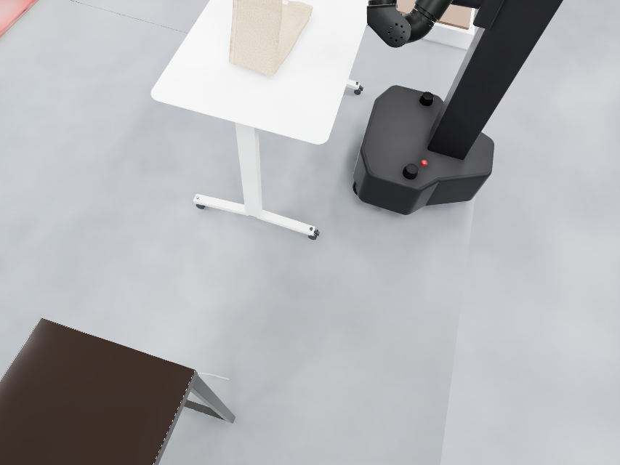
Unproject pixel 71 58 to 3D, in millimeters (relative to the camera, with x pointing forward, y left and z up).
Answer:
(2539, 1376, 1007)

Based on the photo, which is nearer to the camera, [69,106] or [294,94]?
[294,94]

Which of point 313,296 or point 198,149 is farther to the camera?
point 198,149

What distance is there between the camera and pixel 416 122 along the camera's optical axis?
2.064 m

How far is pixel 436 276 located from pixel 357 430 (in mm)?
782

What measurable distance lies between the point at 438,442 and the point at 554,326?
78.0 centimetres

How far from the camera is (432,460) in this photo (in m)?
1.650

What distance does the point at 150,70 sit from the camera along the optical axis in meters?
2.537

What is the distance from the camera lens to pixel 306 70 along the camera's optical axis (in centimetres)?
151.2

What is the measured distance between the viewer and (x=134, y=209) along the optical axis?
6.866 feet

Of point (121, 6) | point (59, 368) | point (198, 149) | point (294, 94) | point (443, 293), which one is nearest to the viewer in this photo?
point (59, 368)

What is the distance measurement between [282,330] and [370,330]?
0.384 meters

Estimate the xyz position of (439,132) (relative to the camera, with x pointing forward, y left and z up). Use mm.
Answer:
(1873, -571, 440)

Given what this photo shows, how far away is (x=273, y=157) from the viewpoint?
7.530 feet

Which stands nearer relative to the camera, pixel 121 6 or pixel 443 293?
pixel 443 293

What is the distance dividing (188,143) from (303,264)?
921 mm

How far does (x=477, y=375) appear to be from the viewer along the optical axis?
5.953 ft

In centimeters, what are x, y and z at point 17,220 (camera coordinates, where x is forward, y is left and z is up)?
(202.8, 134.2, 5.5)

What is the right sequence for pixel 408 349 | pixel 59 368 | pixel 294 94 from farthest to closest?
pixel 408 349 > pixel 294 94 > pixel 59 368

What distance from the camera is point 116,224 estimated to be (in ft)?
6.720

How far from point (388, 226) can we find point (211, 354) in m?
1.022

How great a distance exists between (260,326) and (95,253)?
0.824 meters

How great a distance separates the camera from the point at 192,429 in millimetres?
1657
